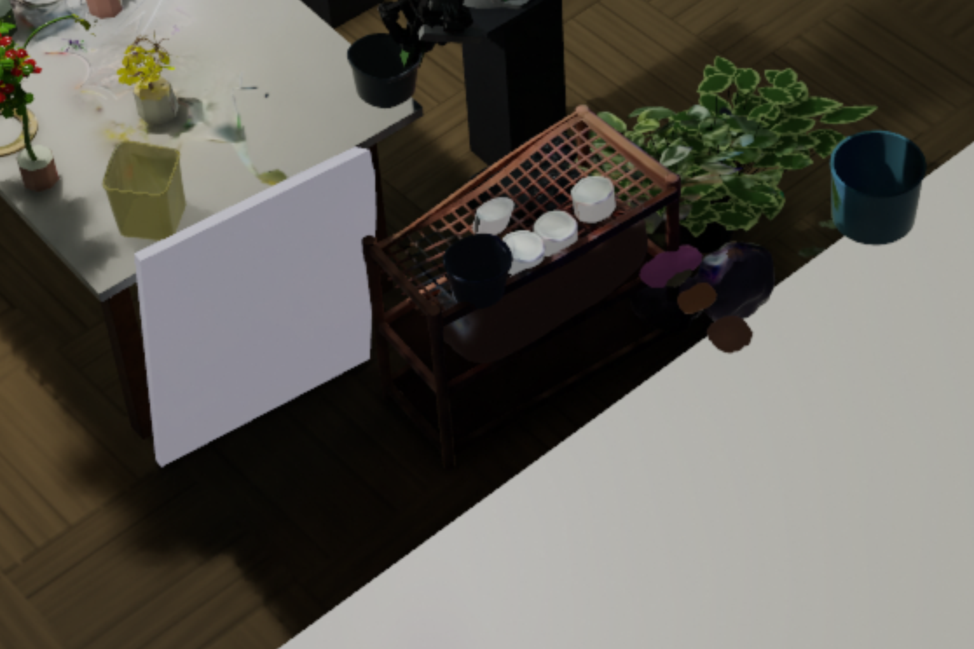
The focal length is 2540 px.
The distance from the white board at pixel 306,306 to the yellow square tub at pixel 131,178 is 1 foot.
